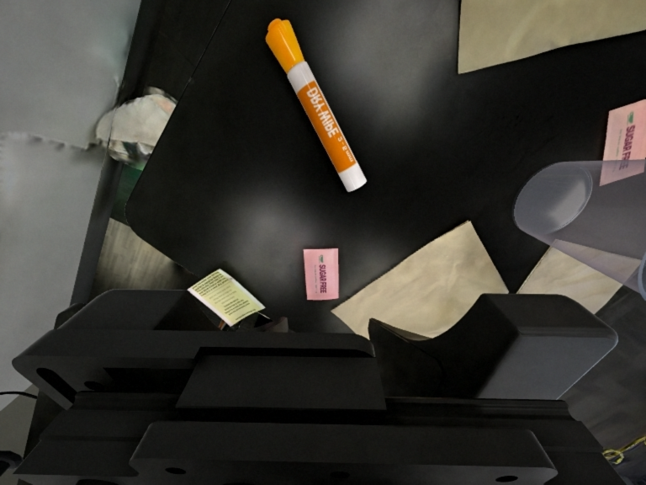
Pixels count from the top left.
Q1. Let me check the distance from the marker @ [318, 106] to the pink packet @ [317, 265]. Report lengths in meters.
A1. roughly 0.137 m

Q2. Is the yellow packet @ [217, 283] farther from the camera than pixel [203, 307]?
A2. Nope

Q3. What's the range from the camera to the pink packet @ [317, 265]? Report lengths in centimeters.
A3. Estimated at 22.4 cm.

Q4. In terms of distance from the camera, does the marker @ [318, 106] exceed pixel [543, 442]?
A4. Yep

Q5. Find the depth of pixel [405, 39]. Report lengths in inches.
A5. It's roughly 6.2 in from the lens.

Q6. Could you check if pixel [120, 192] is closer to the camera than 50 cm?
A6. Nope

